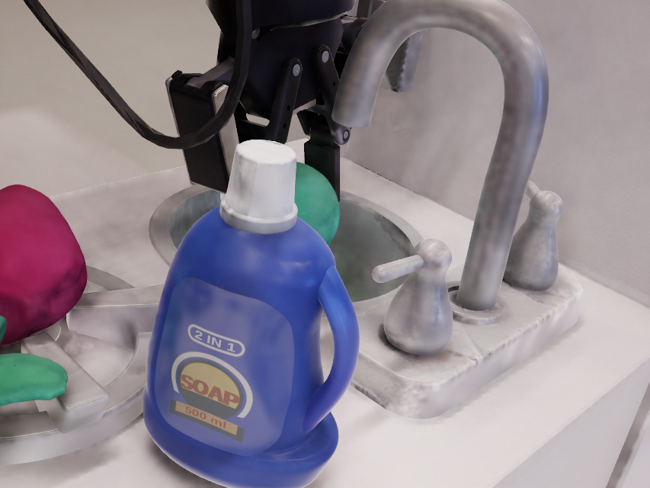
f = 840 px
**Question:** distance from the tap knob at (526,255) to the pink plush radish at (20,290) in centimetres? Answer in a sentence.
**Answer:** The pink plush radish at (20,290) lies at a distance from the tap knob at (526,255) of about 25 cm.

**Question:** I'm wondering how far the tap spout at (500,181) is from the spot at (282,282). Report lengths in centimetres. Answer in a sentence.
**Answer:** Between the spot at (282,282) and the tap spout at (500,181), the distance is 15 cm.

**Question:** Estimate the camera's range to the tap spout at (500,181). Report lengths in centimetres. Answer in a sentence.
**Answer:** By my estimate, the tap spout at (500,181) is 38 cm from the camera.

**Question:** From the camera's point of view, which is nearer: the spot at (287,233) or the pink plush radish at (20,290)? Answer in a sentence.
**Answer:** In the comparison between the spot at (287,233) and the pink plush radish at (20,290), the closer to the camera is the spot at (287,233).

